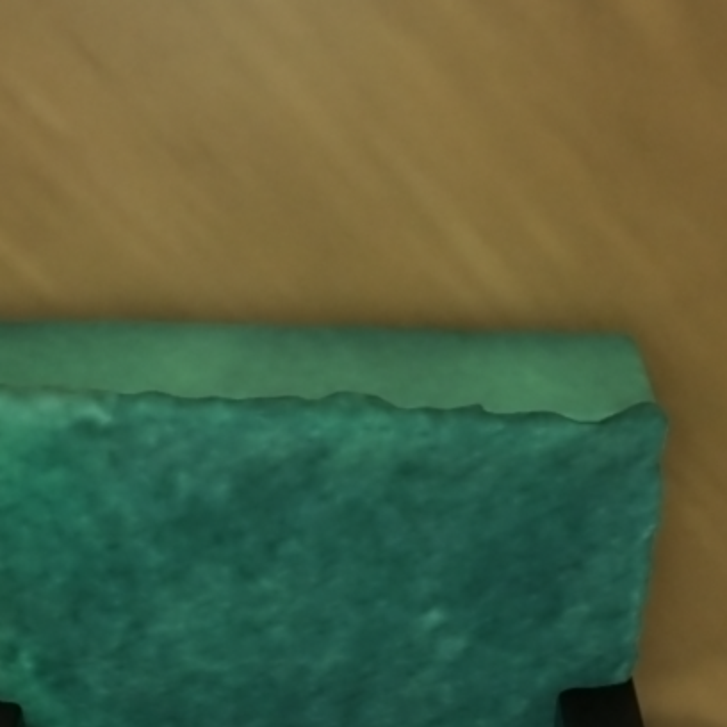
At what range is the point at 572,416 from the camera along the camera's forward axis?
0.094 m

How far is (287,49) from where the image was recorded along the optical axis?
3.49 inches

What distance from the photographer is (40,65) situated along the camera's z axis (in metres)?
0.089

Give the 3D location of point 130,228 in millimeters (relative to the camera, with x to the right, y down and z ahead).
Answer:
(-19, -11, 97)

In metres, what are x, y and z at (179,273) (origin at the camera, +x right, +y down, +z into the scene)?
(-0.015, -0.008, 0.100)

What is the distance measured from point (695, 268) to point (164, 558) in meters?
0.050

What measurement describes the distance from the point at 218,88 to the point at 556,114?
1.03 inches

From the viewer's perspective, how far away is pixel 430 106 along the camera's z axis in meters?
0.092

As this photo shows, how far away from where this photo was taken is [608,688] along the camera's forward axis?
111 mm

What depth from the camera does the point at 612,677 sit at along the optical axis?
0.111 metres

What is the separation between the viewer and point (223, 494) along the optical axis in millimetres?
95

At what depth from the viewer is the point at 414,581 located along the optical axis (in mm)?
101

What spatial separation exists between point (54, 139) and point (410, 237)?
29 mm

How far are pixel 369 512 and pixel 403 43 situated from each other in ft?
0.120

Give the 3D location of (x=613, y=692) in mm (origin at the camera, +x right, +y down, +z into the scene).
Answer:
(22, 29, 111)

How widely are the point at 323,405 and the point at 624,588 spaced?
3.1 cm

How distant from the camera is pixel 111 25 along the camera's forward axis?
8.7 centimetres

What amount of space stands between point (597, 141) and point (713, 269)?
16 millimetres
